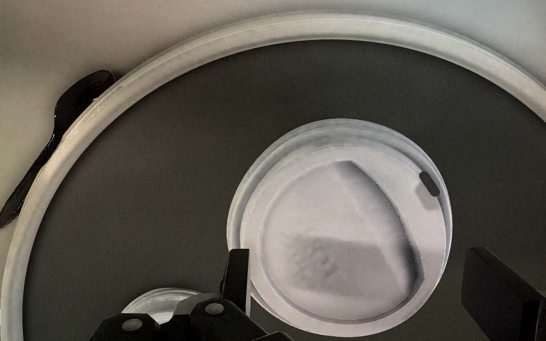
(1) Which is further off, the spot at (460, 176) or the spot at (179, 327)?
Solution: The farther one is the spot at (460, 176).
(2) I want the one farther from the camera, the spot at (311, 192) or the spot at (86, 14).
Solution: The spot at (86, 14) is further away.
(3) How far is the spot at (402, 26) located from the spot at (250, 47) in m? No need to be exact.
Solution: 0.09 metres or so.
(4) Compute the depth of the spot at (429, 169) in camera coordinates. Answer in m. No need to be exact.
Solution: Maybe 0.19 metres.
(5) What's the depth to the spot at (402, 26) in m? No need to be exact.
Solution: Its depth is about 0.27 metres.
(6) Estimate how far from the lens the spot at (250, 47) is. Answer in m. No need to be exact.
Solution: Its depth is about 0.28 metres.
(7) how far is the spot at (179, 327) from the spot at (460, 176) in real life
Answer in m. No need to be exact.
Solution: That's roughly 0.24 metres.
